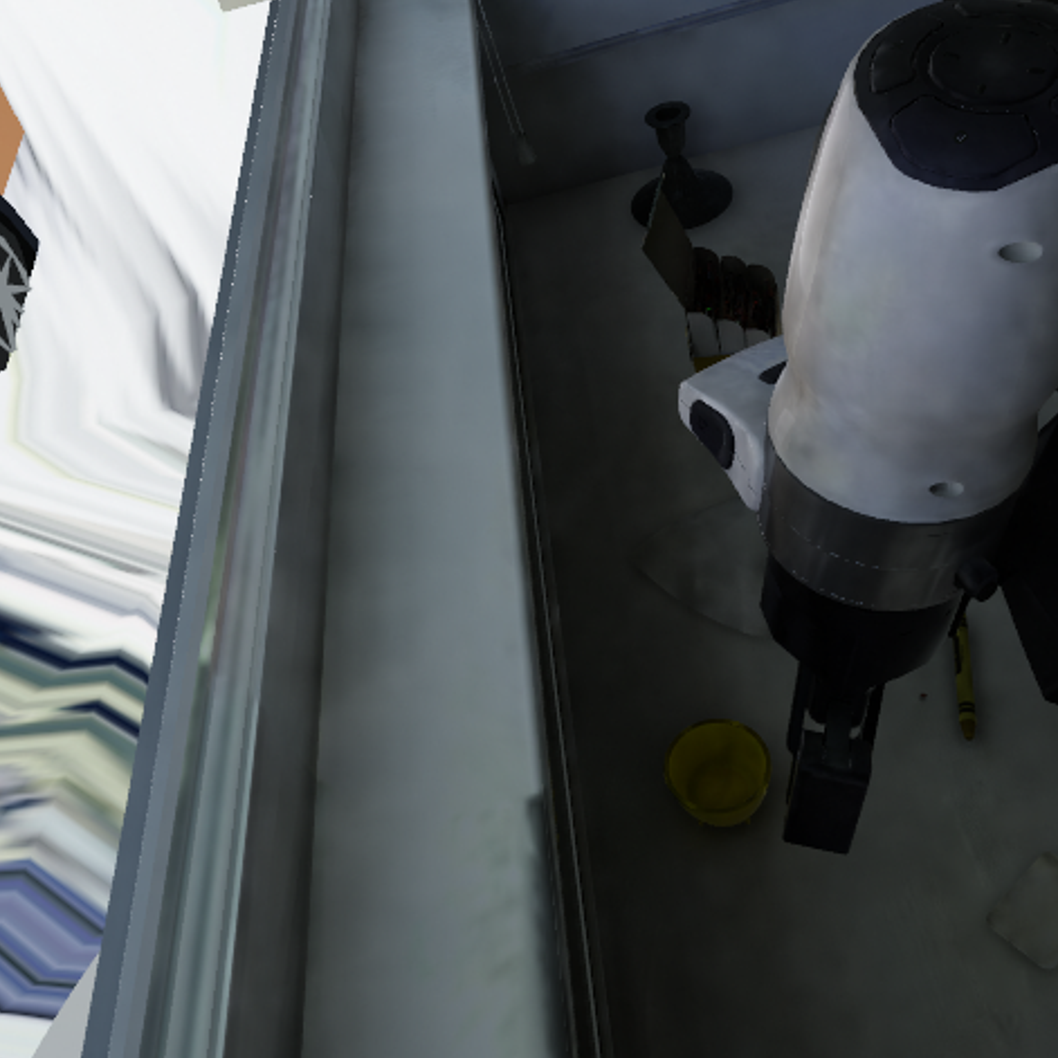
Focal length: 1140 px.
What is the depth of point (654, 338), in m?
0.95
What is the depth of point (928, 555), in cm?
37.3
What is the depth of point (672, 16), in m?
0.98
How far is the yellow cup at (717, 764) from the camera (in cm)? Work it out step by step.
True size ≈ 6.1 cm
Endpoints: (717, 718), (717, 826)
Apparent size = 826 - 718 = 108 px
Distance = focal length × true size / apparent size = 1140 × 6.1 / 108 = 64.4 cm
